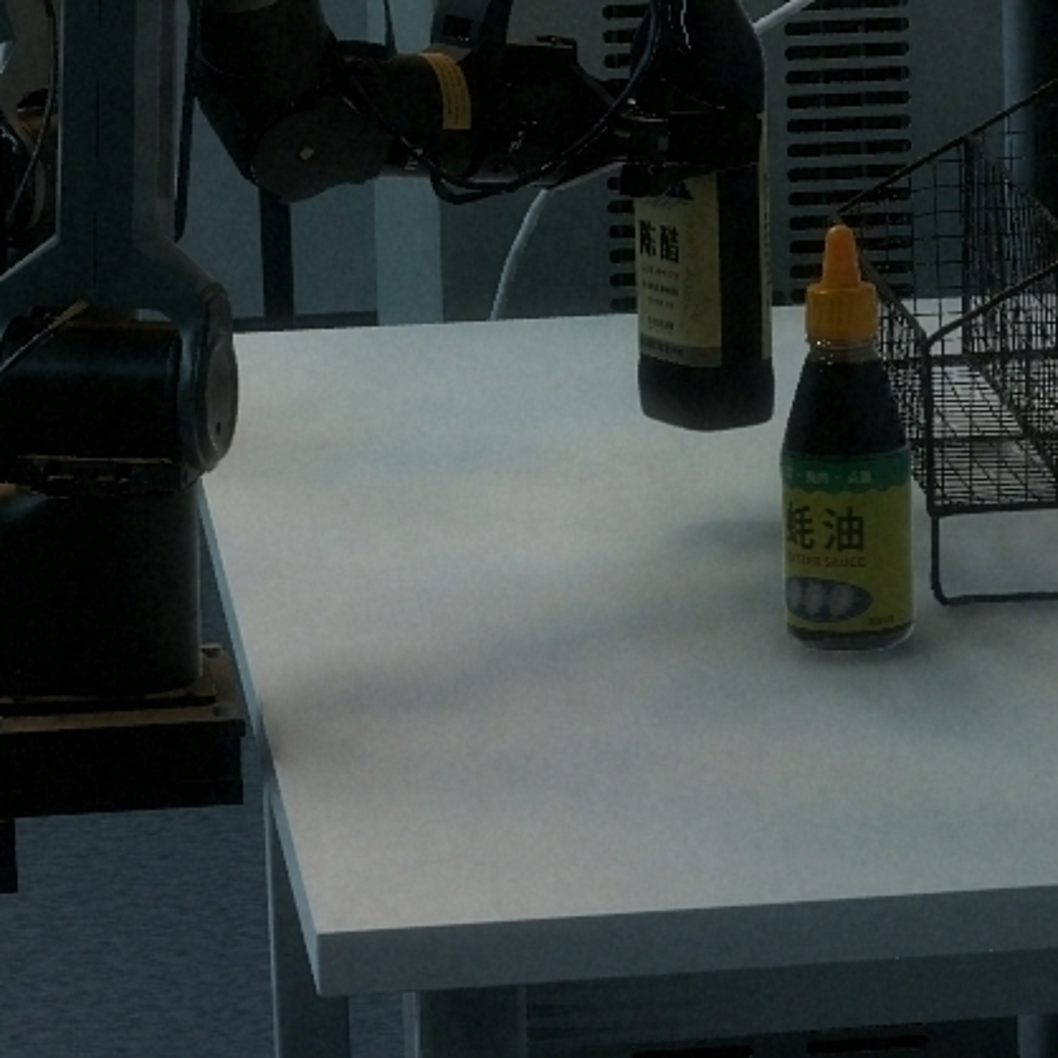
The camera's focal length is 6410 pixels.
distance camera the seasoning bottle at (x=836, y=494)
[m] About 2.72m.
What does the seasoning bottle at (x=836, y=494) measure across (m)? About 0.05m.
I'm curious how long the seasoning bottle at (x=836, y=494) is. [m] About 0.13m.
